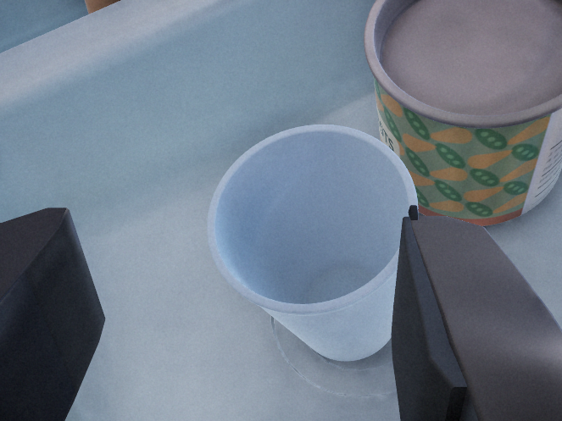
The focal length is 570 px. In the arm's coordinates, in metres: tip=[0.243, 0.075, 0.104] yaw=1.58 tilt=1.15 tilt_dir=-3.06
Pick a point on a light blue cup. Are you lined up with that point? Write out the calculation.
Light blue cup: at (316, 252)
Going straight down, the gripper lands at: (325, 392)
Error right in the image ≈ 0.000 m
Error up in the image ≈ 0.040 m
Image right, in the arm's axes = (cos(yaw), sin(yaw)) = (cos(1.58), sin(1.58)) = (-0.009, 1.000)
Image up, in the arm's axes = (-sin(yaw), cos(yaw)) = (-1.000, -0.009)
Move = error right × image right + error up × image up = 0.000 × (-0.009, 1.000) + 0.040 × (-1.000, -0.009) = (-0.040, 0.000) m
New position = tip + move = (0.243, 0.075) + (-0.040, 0.000) = (0.203, 0.075) m
Length of the move = √((-0.040)² + 0.000²) = 0.040 m
Lined up (within 0.02 m)? 0.040 ≥ 0.02, so no
